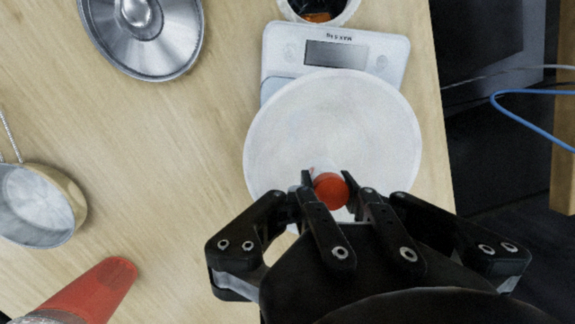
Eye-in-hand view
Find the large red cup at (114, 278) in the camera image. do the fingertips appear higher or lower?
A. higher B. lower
A
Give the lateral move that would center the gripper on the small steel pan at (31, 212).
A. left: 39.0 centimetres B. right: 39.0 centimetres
A
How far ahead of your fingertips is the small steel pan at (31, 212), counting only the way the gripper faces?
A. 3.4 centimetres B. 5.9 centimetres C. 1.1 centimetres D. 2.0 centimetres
B
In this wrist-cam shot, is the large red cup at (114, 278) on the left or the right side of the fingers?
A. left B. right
A
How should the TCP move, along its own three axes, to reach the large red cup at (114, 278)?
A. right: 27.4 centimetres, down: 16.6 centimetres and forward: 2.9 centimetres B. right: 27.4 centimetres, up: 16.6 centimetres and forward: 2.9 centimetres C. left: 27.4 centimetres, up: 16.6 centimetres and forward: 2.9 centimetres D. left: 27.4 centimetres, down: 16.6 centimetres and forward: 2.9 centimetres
D
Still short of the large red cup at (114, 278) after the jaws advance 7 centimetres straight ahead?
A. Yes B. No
B
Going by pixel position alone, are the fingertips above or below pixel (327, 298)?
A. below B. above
B
